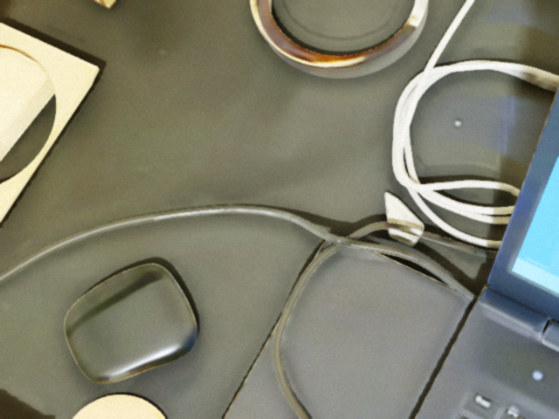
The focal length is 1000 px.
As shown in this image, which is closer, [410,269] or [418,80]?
[410,269]

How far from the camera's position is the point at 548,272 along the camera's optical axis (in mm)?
410

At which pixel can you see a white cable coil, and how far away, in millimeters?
(426, 76), 510 millimeters

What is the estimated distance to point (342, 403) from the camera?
17.72 inches

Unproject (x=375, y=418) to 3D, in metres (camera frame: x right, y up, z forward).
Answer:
(0.043, -0.094, 0.446)

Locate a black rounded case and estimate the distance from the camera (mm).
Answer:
(136, 314), 478 mm

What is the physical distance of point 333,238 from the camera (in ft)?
1.550

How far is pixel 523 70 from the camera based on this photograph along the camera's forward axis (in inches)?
20.01

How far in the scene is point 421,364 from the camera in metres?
0.453

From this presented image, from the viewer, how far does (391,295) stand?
0.467 metres

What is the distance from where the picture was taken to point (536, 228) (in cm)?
39.0

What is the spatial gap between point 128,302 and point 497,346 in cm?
17.5

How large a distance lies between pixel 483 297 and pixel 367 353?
59 millimetres

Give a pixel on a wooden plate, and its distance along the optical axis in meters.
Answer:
(72, 85), 0.528 meters

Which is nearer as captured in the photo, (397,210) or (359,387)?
(359,387)

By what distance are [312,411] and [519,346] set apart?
0.097 meters

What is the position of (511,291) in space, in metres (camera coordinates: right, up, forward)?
(0.102, -0.036, 0.438)

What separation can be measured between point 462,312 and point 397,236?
0.172ft

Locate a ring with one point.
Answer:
[354,70]

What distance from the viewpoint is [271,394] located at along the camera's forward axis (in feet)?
1.493
